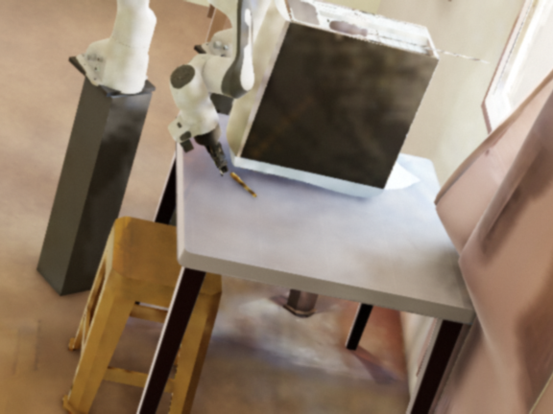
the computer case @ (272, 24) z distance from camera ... 13.6 ft
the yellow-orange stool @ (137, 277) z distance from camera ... 13.9 ft
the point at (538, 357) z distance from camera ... 12.1 ft
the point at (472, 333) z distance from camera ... 13.4 ft
